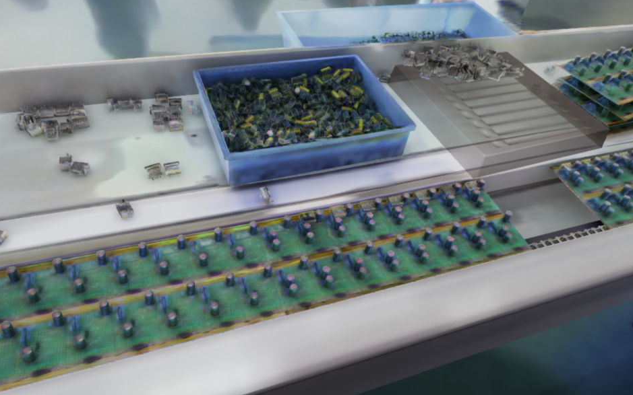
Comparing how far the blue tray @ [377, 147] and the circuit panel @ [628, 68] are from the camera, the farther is the circuit panel.
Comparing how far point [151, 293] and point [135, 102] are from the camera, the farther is point [135, 102].
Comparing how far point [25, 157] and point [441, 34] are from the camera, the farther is point [441, 34].
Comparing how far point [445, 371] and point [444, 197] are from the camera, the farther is point [445, 371].
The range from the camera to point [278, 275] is 14.9 inches.
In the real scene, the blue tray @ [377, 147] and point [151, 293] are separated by 9.9 inches, point to point.
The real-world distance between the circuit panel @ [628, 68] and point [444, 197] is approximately 14.4 inches.
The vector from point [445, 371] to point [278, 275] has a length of 35.2 inches.
